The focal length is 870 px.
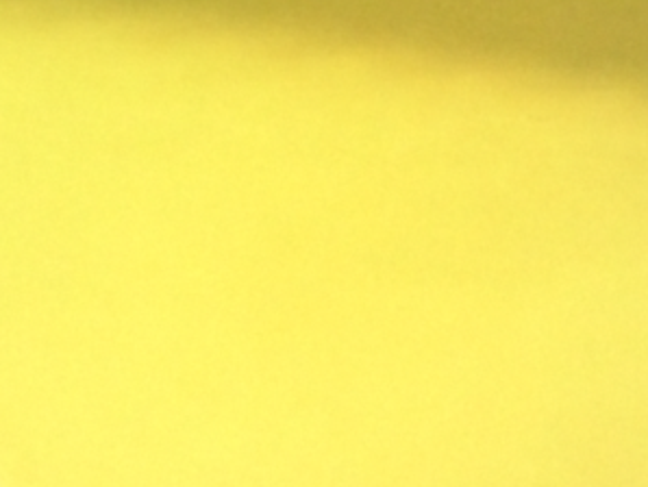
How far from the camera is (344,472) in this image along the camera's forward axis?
64mm

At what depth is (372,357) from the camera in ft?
0.180

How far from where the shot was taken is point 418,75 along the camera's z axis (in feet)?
0.140

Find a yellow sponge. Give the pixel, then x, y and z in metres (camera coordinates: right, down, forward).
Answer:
[605, 403], at (0.019, 0.011, 0.057)

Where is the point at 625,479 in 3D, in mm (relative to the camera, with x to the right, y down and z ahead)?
(22, 17, 63)

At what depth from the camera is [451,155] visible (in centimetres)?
4.4

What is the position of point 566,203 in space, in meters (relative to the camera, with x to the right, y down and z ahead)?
(0.013, -0.002, 0.046)

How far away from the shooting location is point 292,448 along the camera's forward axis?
2.44 inches

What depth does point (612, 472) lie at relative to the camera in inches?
2.46

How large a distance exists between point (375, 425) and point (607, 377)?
0.016 metres

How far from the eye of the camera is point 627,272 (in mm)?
49

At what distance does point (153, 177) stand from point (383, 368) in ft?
0.065

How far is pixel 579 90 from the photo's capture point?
43 mm

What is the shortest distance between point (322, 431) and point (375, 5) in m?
0.030
